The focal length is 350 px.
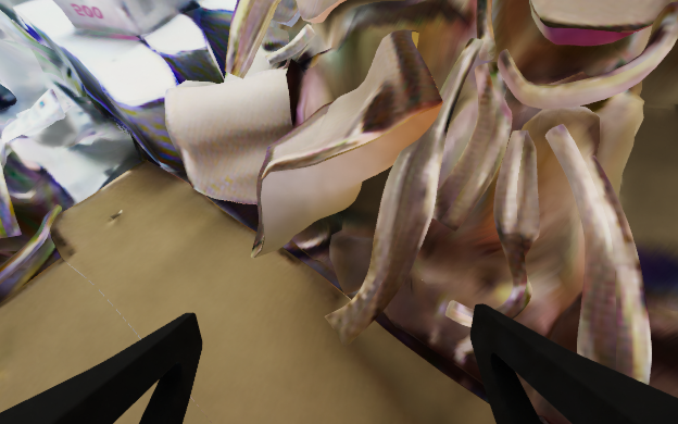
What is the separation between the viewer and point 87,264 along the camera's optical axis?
266 millimetres

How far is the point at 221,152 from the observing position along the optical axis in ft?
0.831

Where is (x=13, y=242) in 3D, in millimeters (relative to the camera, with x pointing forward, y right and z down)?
(280, -261, 25)

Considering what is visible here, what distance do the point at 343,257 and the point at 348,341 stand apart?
72 mm

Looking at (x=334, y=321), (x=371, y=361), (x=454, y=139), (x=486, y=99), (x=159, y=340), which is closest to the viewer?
(x=159, y=340)

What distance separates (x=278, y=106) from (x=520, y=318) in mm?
185

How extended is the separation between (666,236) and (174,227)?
30.0cm

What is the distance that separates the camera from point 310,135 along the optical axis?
0.694 ft

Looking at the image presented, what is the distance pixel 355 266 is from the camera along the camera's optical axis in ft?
0.633

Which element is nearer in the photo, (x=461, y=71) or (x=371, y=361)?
(x=461, y=71)

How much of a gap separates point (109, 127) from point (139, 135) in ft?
0.381

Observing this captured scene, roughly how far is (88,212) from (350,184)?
26.3cm

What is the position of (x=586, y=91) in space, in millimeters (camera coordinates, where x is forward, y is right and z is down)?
(102, 72, -35)

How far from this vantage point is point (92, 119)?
40.7 cm

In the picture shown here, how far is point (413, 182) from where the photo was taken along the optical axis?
135 mm

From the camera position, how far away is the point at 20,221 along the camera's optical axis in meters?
0.288

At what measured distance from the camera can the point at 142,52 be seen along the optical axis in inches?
13.03

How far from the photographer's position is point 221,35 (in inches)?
16.72

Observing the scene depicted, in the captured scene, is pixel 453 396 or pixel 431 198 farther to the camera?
pixel 453 396

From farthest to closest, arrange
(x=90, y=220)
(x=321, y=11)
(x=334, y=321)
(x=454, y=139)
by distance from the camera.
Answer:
(x=90, y=220)
(x=321, y=11)
(x=454, y=139)
(x=334, y=321)

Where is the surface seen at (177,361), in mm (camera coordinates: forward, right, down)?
(97, -45, 41)

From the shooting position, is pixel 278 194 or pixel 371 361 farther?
pixel 371 361

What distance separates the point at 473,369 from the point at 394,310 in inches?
2.85
